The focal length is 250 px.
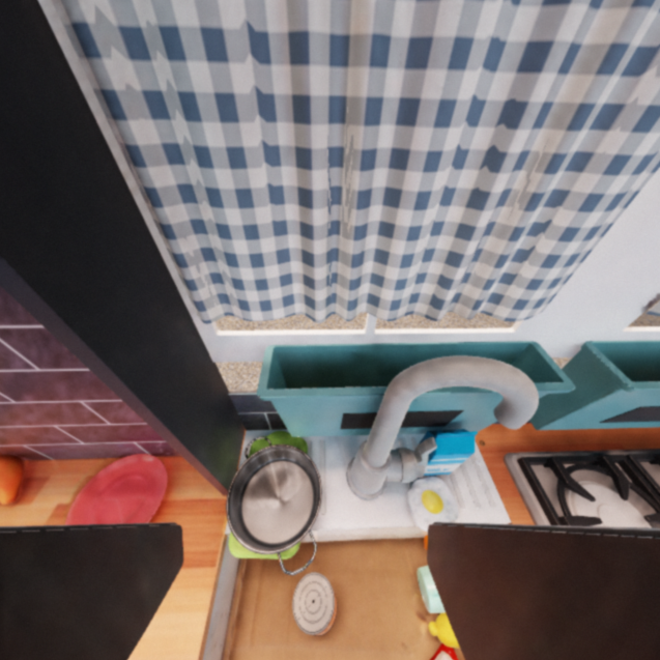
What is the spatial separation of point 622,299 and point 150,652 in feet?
1.626

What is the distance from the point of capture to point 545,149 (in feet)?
0.413

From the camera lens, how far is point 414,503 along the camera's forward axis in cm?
28.8

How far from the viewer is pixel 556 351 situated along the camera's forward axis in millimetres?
253

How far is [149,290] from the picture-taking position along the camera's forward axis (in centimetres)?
15.6

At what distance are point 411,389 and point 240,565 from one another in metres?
0.343

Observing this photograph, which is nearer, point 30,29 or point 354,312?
point 30,29

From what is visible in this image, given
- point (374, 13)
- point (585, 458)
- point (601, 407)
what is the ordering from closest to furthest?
point (374, 13)
point (601, 407)
point (585, 458)

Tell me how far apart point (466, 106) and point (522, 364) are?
229 millimetres

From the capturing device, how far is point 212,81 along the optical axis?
0.102 meters

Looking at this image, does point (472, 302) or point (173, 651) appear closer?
point (472, 302)

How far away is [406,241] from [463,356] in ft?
0.254

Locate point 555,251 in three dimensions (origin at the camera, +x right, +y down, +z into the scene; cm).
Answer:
(14.5, -5.0, 16.1)

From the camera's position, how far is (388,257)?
16.3cm

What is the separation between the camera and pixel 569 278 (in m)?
0.186

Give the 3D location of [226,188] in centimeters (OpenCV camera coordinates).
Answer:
(-5.3, -7.3, 12.9)

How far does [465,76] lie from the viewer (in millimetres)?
105
